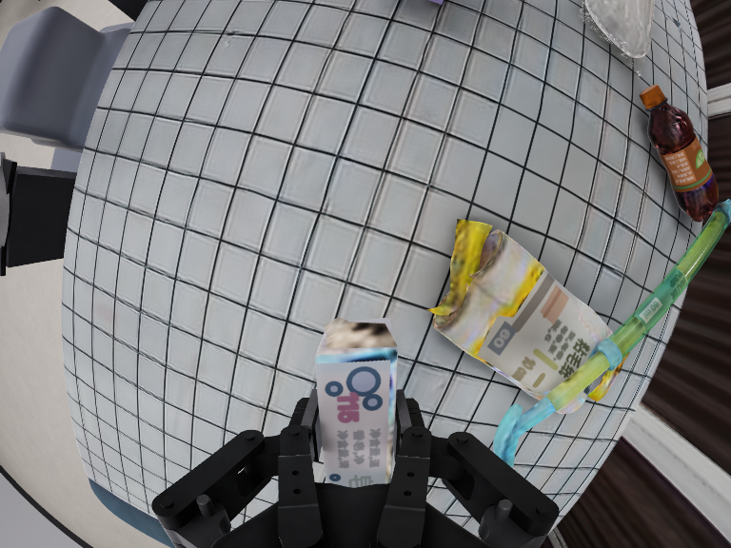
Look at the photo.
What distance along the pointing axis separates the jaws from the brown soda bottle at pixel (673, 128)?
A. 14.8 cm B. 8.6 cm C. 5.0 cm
C. 5.0 cm
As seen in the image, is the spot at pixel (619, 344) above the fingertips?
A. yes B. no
A. yes
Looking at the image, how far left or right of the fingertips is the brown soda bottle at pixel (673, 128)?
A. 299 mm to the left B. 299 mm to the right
B. 299 mm to the right
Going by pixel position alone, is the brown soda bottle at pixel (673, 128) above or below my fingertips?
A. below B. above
B. above
